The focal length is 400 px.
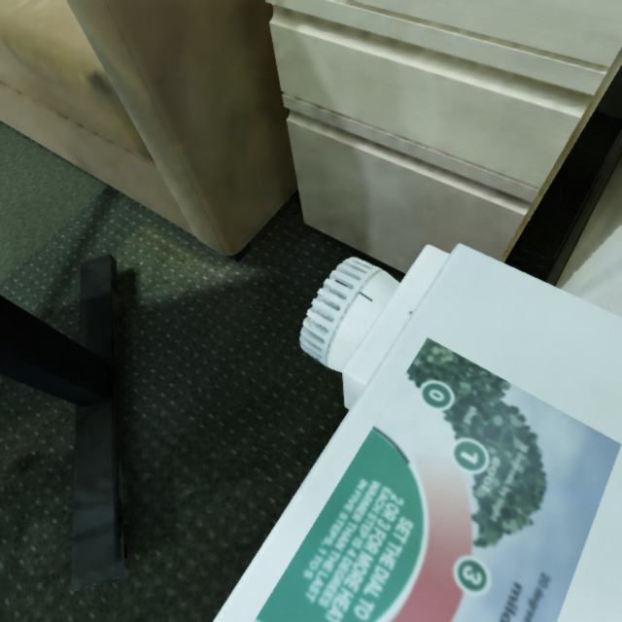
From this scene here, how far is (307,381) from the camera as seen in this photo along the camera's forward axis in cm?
77.5

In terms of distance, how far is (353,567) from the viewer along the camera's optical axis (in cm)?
13.1

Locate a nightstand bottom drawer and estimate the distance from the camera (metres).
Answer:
(413, 199), 0.606 metres

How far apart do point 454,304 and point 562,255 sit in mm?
781

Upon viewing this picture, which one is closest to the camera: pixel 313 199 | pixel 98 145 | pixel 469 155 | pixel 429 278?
pixel 429 278

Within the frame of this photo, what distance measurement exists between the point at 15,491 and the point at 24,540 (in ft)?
0.30

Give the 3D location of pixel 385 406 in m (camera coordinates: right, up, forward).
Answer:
(0.028, -0.037, 0.153)

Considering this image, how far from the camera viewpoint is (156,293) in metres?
0.91

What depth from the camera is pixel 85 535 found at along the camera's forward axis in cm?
63.1

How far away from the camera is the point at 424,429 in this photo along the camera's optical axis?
0.15 meters

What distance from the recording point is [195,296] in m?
0.89

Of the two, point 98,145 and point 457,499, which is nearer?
point 457,499

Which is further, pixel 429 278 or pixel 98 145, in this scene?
pixel 98 145

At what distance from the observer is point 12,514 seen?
0.72 metres

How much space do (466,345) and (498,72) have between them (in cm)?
37.6

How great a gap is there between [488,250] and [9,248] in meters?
1.14

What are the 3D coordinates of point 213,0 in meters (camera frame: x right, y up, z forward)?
(-0.127, 0.405, 0.521)

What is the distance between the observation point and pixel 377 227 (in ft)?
2.35
